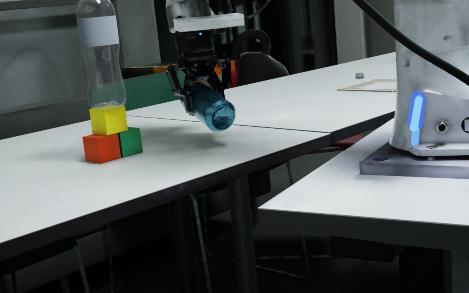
Checking the cardboard sheet at (383, 87) against the blue can at (203, 101), the farther from the camera turns out to be the cardboard sheet.
